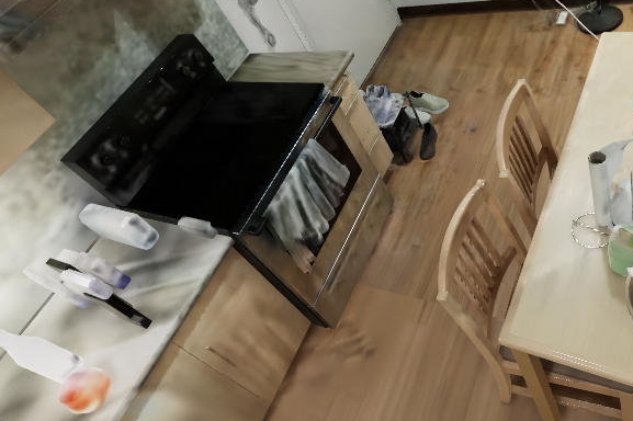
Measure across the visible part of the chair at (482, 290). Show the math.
Real size ≈ 55.9 cm
Opposite edges: (478, 180), (485, 359)
Apparent size = sqrt((485 - 478)^2 + (359 - 180)^2) = 179 px
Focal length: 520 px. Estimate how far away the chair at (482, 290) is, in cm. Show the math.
Depth = focal length * real size / apparent size = 520 * 55.9 / 179 = 162.4 cm
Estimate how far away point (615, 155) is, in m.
1.429
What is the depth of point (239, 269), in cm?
198.6
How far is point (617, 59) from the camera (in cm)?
190.3
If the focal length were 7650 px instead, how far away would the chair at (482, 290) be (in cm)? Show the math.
Depth = focal length * real size / apparent size = 7650 * 55.9 / 179 = 2389.0 cm
